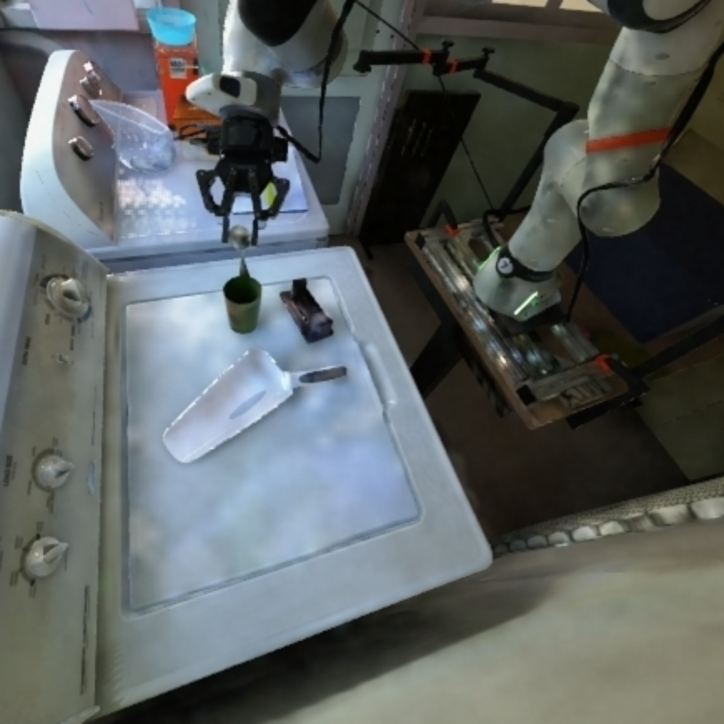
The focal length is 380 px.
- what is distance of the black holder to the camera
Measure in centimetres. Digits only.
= 74.6
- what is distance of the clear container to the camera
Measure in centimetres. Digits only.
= 101.1
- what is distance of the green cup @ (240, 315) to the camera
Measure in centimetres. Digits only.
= 69.8
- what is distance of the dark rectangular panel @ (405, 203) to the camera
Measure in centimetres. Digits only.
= 208.1
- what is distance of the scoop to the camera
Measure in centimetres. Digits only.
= 63.0
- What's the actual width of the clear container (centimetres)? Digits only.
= 13.3
